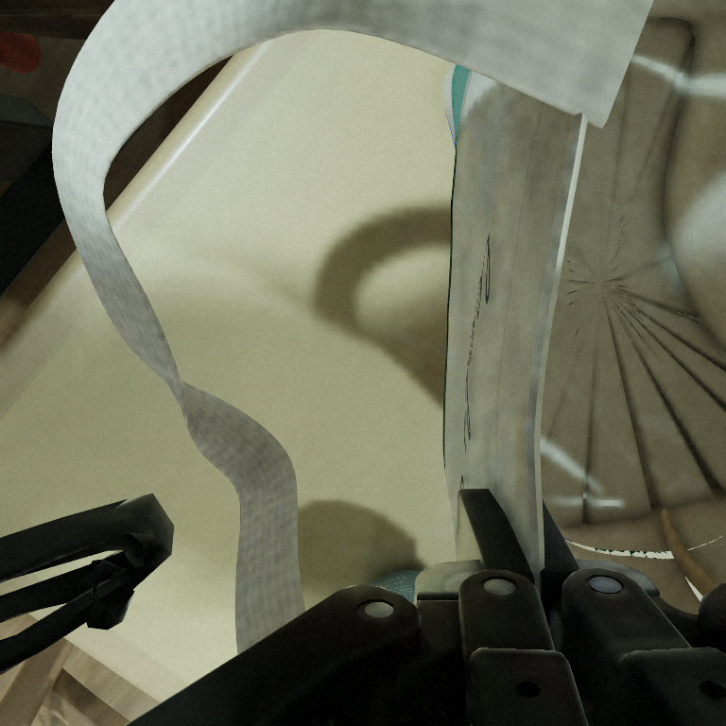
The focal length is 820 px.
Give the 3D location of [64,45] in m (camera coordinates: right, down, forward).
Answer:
(-0.419, -0.445, 1.155)

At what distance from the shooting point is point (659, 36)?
436 millimetres

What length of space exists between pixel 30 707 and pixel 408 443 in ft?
1.598

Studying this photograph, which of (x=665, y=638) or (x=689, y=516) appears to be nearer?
(x=665, y=638)

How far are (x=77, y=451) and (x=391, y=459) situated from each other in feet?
0.632

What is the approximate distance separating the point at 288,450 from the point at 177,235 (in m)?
0.146

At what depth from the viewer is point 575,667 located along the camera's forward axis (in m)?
0.121

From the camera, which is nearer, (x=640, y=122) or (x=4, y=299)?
(x=640, y=122)

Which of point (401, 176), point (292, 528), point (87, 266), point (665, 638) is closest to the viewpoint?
point (665, 638)

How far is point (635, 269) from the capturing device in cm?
46.4

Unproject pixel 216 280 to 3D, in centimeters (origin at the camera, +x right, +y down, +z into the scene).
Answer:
(-8.6, -4.8, 48.2)

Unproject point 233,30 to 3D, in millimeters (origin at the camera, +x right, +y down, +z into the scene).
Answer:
(-25, -65, 160)

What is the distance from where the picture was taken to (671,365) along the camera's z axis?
470 mm

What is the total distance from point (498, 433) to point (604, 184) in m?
0.332

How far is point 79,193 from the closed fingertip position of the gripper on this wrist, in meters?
0.150

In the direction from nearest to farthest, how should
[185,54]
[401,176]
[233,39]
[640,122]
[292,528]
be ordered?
[233,39], [185,54], [292,528], [640,122], [401,176]

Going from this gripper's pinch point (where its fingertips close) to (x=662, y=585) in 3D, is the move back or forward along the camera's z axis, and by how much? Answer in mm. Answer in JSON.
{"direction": "forward", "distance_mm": 266}

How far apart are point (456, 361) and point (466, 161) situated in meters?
0.061

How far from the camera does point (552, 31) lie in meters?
0.113

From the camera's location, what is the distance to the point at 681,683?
9.2 cm

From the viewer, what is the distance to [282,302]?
0.488m

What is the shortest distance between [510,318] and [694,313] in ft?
1.198

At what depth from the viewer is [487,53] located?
0.113 meters

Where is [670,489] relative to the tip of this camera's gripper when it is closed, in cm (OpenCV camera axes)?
(15.6, 4.1, 32.1)

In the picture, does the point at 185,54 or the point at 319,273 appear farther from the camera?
the point at 319,273

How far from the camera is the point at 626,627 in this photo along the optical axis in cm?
11.0

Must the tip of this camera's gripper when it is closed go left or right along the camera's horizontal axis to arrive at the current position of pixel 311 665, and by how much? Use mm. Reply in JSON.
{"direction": "left", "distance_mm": 33}
